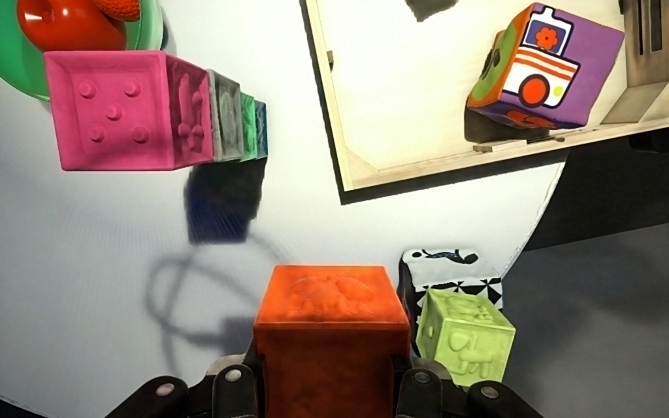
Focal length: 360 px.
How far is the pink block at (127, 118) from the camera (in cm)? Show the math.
Physical size ≈ 5.3 cm
Edges: (127, 50), (128, 170)
Size in the image = sqrt((128 - 127)^2 + (170 - 50)^2) = 120 px
Distance from the camera = focal length * physical size / size in the image = 360 * 5.3 / 120 = 15.9 cm
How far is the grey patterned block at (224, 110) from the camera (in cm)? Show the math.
Physical size ≈ 5.4 cm
Edges: (223, 75), (226, 160)
Size in the image = sqrt((226 - 223)^2 + (160 - 75)^2) = 85 px
Distance from the camera = focal length * physical size / size in the image = 360 * 5.4 / 85 = 22.9 cm
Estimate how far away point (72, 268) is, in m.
0.414
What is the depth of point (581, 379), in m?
0.785
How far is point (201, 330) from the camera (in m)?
0.425
